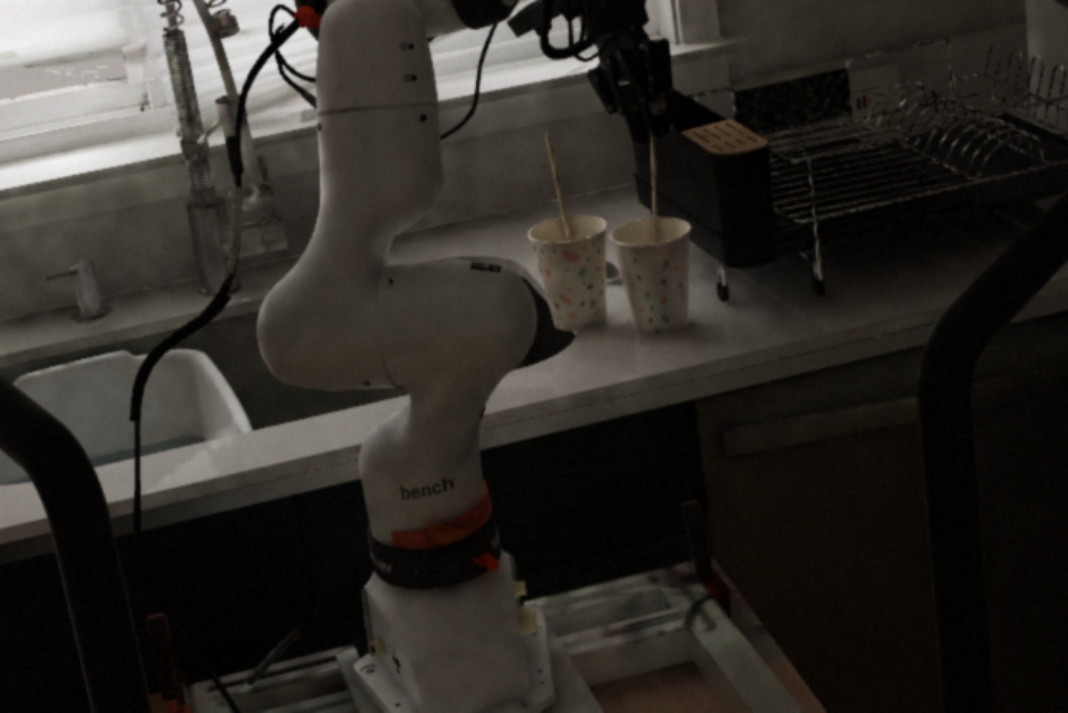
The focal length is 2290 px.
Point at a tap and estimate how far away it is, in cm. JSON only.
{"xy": [178, 78], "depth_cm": 273.3}
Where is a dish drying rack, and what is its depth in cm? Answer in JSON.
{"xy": [938, 180], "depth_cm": 265.1}
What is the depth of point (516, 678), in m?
2.051
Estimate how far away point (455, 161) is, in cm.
294.6
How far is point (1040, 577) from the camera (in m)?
2.623
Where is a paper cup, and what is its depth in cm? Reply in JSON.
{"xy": [649, 263], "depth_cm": 246.7}
